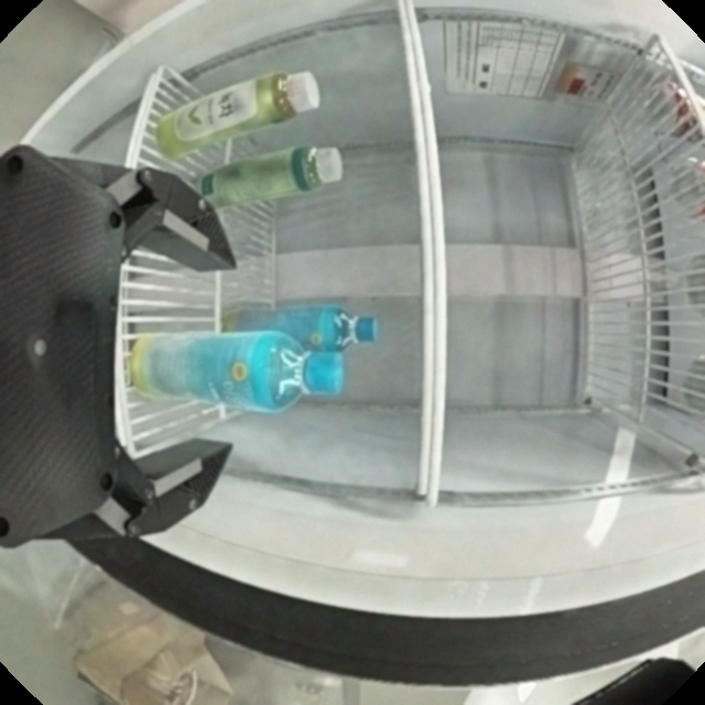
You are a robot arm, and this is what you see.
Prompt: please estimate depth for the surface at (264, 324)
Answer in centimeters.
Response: 39.7 cm

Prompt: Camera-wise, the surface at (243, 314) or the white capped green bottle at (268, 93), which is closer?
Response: the white capped green bottle at (268, 93)

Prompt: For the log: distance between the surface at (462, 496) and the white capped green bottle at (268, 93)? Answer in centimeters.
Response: 38.2 cm

